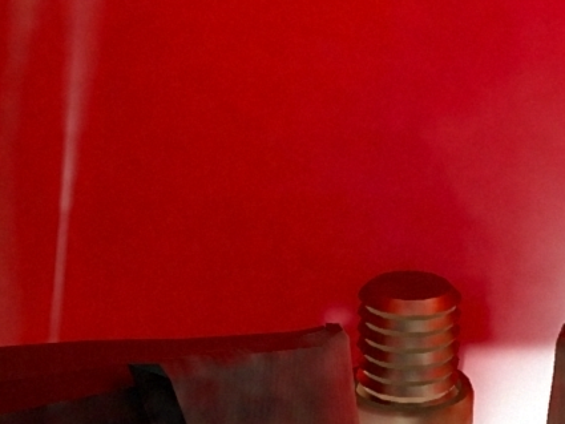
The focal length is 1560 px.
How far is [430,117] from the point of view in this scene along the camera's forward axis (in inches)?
4.46

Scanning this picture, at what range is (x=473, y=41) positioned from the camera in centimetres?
11.1

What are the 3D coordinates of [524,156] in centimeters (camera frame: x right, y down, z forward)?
(1.8, -0.4, 11.4)

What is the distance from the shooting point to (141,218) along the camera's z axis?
0.386 feet

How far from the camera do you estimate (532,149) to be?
0.113 metres

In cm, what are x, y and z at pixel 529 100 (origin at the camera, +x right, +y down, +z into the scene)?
(1.8, -0.8, 11.2)

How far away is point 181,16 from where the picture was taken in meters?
0.113

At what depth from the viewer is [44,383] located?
3.8 centimetres

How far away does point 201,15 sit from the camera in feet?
0.369

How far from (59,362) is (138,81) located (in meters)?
0.069

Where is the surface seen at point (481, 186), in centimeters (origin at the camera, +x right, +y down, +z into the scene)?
(1.5, -0.2, 11.5)

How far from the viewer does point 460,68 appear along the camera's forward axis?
112 millimetres

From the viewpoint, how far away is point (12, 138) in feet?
0.375
